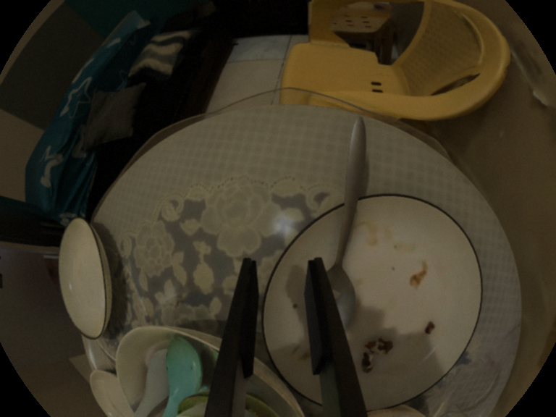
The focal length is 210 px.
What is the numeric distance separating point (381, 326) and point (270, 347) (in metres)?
0.10

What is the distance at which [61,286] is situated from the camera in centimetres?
23.6

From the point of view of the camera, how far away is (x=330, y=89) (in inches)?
22.71

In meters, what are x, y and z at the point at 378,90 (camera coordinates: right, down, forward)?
(0.316, -0.373, 0.546)

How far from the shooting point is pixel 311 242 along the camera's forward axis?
0.17 m

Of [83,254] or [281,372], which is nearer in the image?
[281,372]

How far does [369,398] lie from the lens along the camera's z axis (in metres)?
0.13

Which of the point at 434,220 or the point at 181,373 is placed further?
the point at 181,373

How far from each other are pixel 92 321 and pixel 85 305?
3.7 cm

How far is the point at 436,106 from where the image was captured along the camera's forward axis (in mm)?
269

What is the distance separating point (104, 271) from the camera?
209 millimetres

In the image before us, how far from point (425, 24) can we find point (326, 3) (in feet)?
1.08

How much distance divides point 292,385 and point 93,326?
1.115 ft

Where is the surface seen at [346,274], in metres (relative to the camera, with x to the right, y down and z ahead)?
(0.059, 0.057, 0.172)

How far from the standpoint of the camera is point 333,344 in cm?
6.3

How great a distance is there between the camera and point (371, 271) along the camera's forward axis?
17.1cm

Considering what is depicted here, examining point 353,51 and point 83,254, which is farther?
point 353,51
